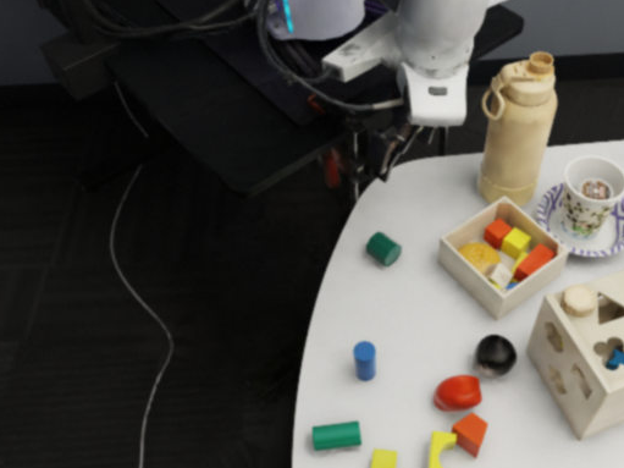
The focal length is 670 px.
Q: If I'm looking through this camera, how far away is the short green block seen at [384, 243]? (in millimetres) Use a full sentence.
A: The estimated depth of the short green block seen at [384, 243] from the camera is 994 millimetres.
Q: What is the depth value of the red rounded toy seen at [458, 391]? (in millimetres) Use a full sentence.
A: The estimated depth of the red rounded toy seen at [458, 391] from the camera is 832 millimetres.
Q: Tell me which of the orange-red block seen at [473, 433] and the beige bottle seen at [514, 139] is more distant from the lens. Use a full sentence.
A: Given the orange-red block seen at [473, 433] and the beige bottle seen at [514, 139], the farther one from the lens is the beige bottle.
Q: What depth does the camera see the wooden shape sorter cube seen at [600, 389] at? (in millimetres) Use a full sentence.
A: Judging by eye, the wooden shape sorter cube seen at [600, 389] is 724 millimetres from the camera.
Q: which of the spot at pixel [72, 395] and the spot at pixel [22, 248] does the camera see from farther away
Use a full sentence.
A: Comparing the spot at pixel [72, 395] with the spot at pixel [22, 248], the object at greater depth is the spot at pixel [22, 248].
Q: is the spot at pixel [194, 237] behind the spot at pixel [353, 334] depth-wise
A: Yes
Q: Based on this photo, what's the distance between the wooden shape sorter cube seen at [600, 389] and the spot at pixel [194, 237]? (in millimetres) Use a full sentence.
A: A straight line from the wooden shape sorter cube seen at [600, 389] to the spot at pixel [194, 237] would be 1434 millimetres long.
